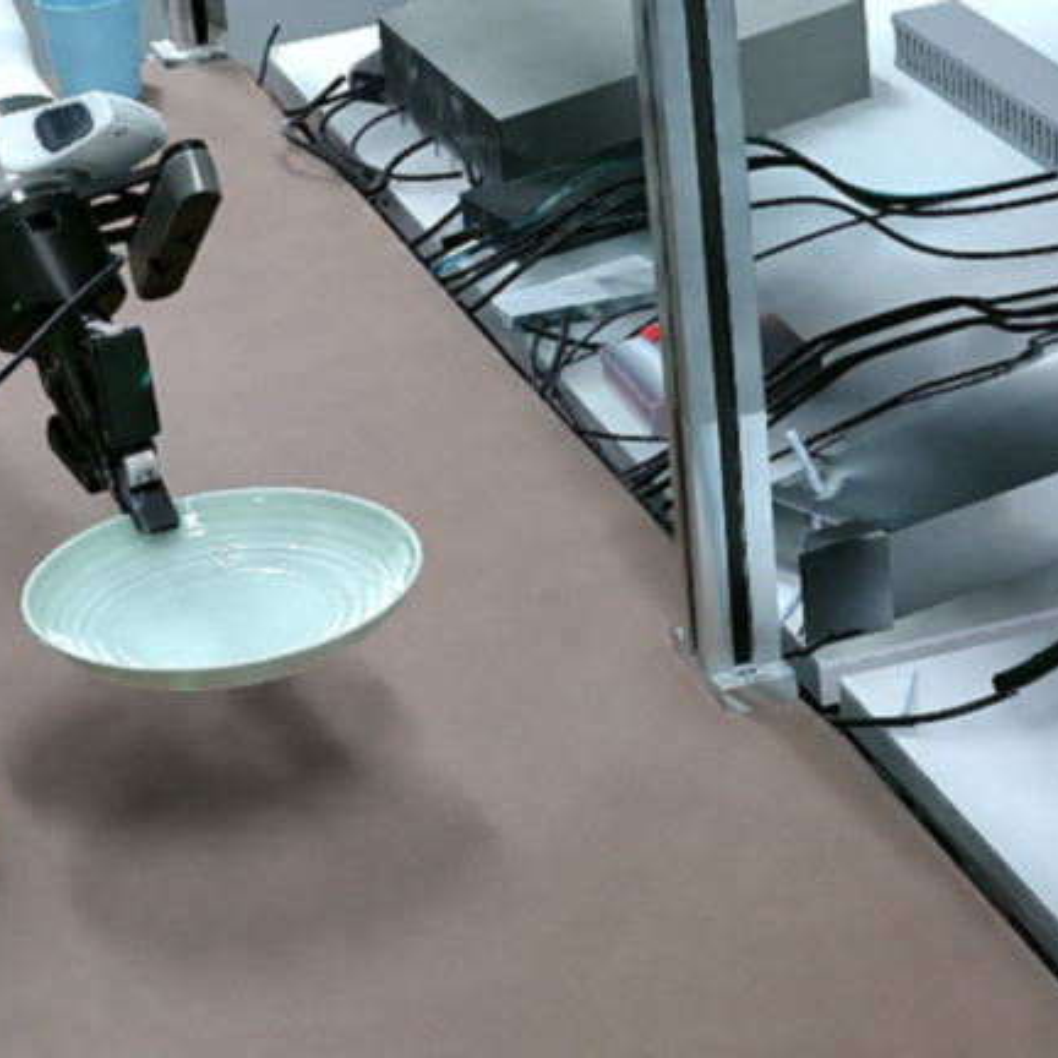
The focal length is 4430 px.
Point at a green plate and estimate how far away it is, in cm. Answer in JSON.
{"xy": [118, 589], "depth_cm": 222.4}
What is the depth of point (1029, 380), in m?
2.455
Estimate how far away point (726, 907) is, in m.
2.047
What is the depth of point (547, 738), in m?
2.225
